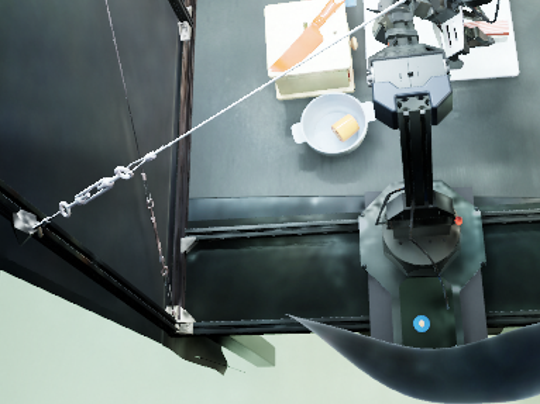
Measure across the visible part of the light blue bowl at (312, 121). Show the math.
Real size ≈ 12.5 cm
Opposite edges: (304, 109), (365, 136)
Size in pixels = √((365 - 304)² + (136 - 109)²) = 67 px
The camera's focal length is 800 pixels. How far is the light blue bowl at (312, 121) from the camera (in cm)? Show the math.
Distance = focal length × real size / size in pixels = 800 × 12.5 / 67 = 149.3 cm
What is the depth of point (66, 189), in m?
1.01
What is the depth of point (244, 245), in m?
1.43
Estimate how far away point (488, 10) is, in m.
1.54
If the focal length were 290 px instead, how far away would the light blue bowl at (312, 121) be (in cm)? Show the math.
Distance = focal length × real size / size in pixels = 290 × 12.5 / 67 = 54.1 cm
